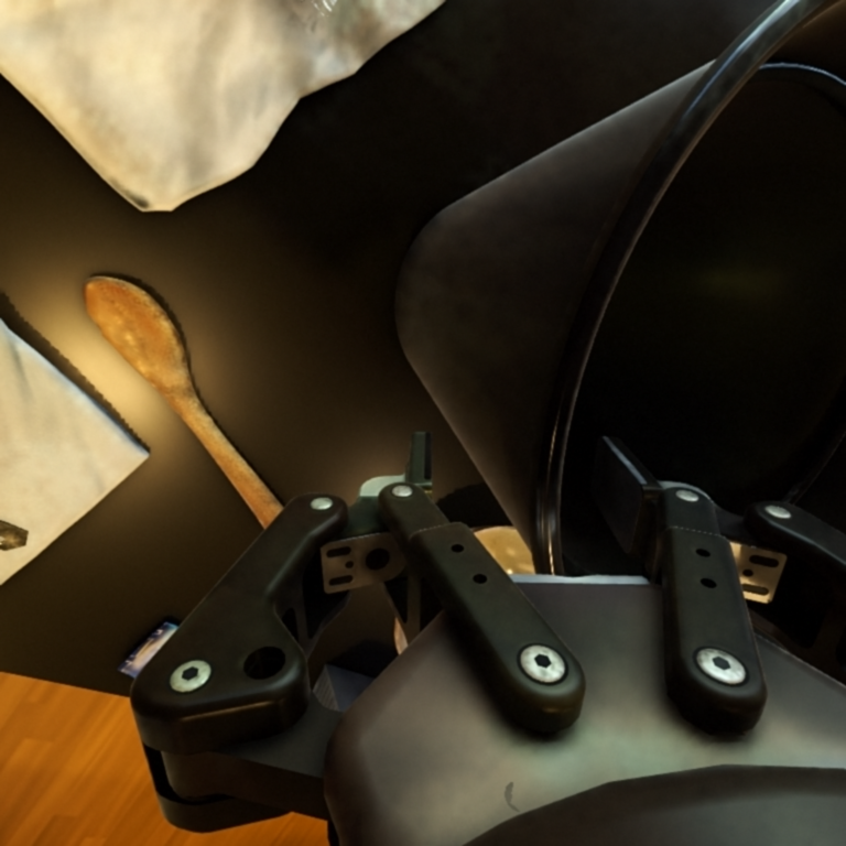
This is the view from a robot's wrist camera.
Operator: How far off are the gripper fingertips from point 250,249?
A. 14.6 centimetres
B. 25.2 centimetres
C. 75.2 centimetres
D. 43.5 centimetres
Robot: B.
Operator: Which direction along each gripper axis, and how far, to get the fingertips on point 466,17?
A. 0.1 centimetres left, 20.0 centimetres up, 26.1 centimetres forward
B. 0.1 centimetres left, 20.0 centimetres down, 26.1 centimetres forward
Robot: A.
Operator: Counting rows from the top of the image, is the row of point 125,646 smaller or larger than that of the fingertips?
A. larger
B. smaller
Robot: A.
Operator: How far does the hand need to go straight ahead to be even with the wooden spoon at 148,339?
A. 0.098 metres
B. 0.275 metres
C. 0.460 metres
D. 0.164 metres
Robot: D.
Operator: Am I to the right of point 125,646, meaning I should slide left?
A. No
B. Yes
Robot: B.
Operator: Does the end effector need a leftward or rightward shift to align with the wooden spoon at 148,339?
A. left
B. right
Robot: A.
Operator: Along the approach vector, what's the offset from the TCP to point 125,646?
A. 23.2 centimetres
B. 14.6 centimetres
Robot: B.
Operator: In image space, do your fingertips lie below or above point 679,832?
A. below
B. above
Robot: B.
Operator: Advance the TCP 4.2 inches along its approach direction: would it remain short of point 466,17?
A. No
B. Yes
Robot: B.
